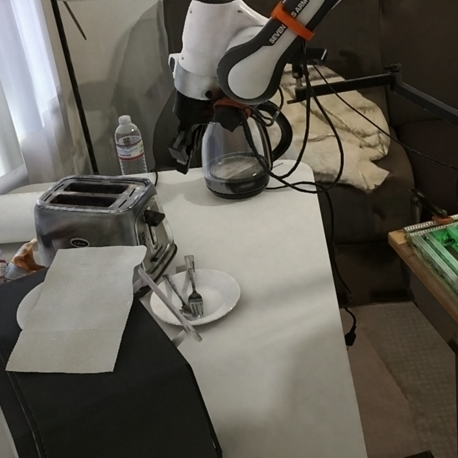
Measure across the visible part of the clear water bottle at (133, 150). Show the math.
Real size ≈ 6.2 cm
Opposite edges: (118, 154), (143, 149)
Apparent size = √((143 - 118)² + (154 - 149)²) = 25 px
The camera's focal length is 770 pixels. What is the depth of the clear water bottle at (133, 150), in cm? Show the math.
Distance = focal length × real size / apparent size = 770 × 6.2 / 25 = 191.0 cm
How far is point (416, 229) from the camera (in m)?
1.53
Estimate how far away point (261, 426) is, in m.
1.15
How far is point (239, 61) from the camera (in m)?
1.16
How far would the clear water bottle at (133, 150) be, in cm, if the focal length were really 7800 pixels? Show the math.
Distance = focal length × real size / apparent size = 7800 × 6.2 / 25 = 1934.4 cm
